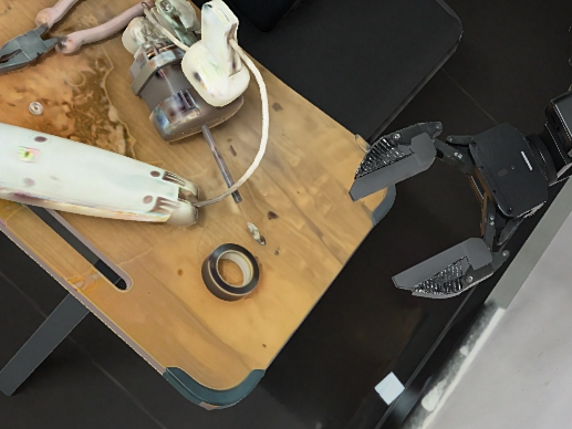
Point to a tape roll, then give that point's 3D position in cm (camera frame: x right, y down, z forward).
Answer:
(228, 252), at (-5.8, 3.8, 121.8)

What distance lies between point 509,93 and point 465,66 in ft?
0.336

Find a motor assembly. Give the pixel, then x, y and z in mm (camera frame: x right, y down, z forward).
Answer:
(205, 96), at (-80, -116, 1197)

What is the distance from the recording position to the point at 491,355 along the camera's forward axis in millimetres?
1783

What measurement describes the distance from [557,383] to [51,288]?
0.700 meters

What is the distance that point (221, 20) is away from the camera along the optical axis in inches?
45.81

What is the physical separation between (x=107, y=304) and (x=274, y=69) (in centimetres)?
62.9

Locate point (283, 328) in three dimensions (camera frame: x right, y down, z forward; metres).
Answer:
(-0.002, 0.116, 1.230)

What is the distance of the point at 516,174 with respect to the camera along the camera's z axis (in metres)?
1.049

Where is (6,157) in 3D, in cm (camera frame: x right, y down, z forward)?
(-25.7, -5.2, 111.8)

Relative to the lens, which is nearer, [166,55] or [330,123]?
[166,55]

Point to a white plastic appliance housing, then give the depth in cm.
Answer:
(1, 150), 111.9 cm

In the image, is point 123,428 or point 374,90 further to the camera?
point 374,90

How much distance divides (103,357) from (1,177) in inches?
24.23

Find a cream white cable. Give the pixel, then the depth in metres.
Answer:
(258, 73), 1.158 metres

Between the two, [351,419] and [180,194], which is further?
[351,419]

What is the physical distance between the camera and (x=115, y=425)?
1650 mm

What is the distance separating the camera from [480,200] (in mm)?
1091

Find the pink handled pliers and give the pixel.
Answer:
(34, 49)

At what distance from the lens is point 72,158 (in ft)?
3.766

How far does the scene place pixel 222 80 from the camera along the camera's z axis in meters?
1.191

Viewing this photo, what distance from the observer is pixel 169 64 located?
1218 millimetres
